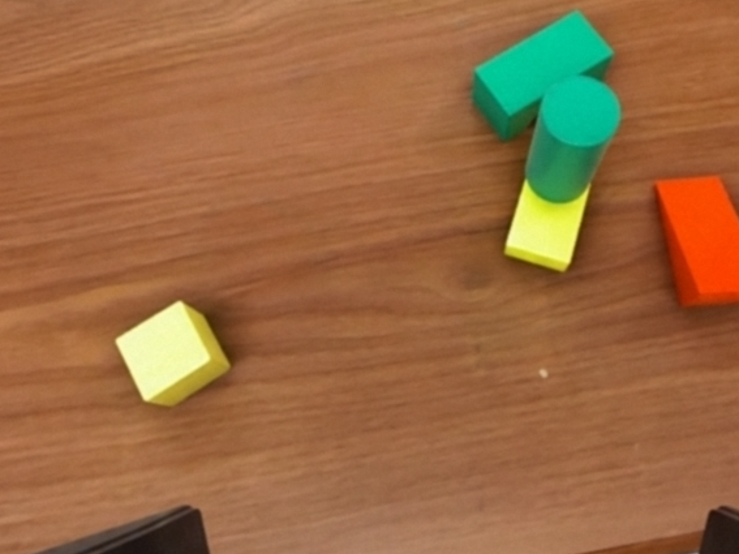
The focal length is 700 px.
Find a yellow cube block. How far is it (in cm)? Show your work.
Pixel: (155, 356)
Endpoints: (134, 378), (212, 331)
Apparent size = sqrt((212 - 134)**2 + (378 - 331)**2) = 91 px
Real size ~ 3.9 cm
Distance = focal length * real size / apparent size = 700 * 3.9 / 91 = 30.0 cm
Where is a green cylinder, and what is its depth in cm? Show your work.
Pixel: (592, 124)
Endpoints: (536, 123), (603, 155)
Apparent size = sqrt((603 - 536)**2 + (155 - 123)**2) = 74 px
Real size ~ 2.9 cm
Distance = focal length * real size / apparent size = 700 * 2.9 / 74 = 27.4 cm
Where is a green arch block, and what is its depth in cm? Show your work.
Pixel: (531, 72)
Endpoints: (480, 111), (599, 36)
Apparent size = sqrt((599 - 480)**2 + (111 - 36)**2) = 141 px
Real size ~ 6.5 cm
Distance = focal length * real size / apparent size = 700 * 6.5 / 141 = 32.3 cm
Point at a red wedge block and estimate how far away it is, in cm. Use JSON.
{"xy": [722, 245], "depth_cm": 30.3}
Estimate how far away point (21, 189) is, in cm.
33.6
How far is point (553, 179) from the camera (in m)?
0.290
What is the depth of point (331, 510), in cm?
28.5
